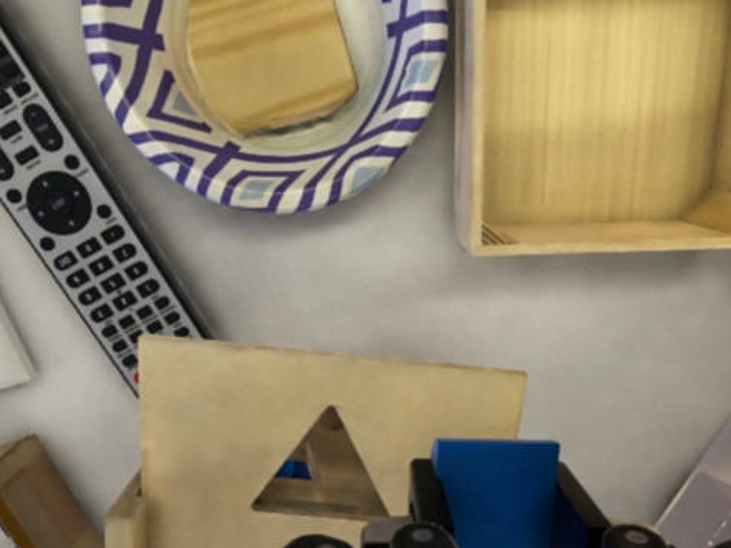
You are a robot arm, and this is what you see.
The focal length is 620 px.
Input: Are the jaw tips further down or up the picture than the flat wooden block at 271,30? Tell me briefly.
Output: The jaw tips are further down in the picture.
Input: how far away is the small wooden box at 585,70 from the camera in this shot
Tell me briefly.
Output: The depth is 29.3 centimetres.
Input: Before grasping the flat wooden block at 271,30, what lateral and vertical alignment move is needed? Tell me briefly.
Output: 7.3 centimetres left and 15.2 centimetres up should do it.
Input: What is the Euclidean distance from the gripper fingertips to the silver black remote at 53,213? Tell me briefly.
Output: 24.2 centimetres from the fingertips.
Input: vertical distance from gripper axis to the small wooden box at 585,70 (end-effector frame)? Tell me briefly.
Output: Target offset 13.7 centimetres up.
